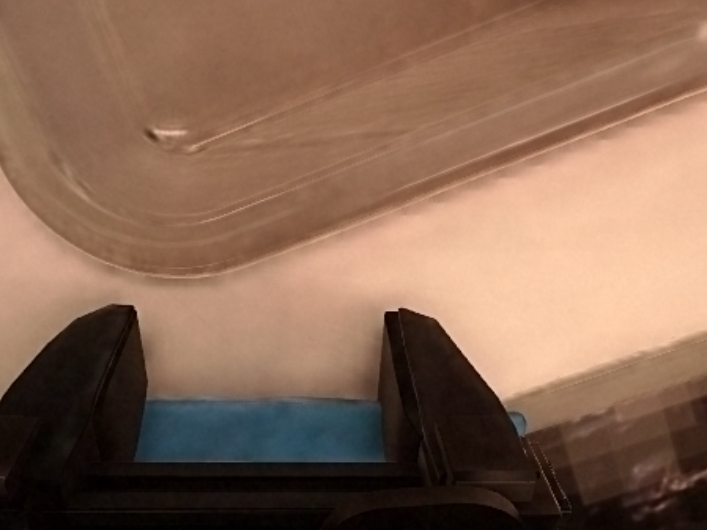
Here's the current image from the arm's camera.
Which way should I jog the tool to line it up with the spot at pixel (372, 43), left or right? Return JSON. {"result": "right"}
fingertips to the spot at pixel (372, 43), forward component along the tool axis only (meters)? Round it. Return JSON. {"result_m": 0.09}
